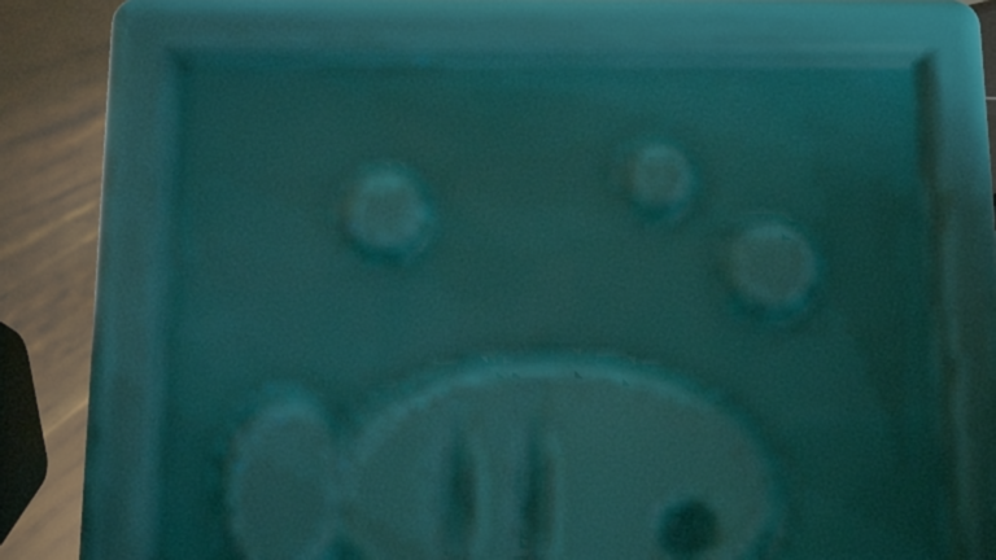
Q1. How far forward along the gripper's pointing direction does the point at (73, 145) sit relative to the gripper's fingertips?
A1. Approx. 16.2 cm

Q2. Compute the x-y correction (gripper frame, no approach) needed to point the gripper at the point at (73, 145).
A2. Left by 9.5 cm; down by 2.8 cm

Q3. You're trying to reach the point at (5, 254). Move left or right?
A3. Left

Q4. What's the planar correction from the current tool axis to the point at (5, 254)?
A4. Left by 10.3 cm; down by 4.3 cm

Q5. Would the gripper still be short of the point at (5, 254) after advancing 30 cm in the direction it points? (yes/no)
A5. No

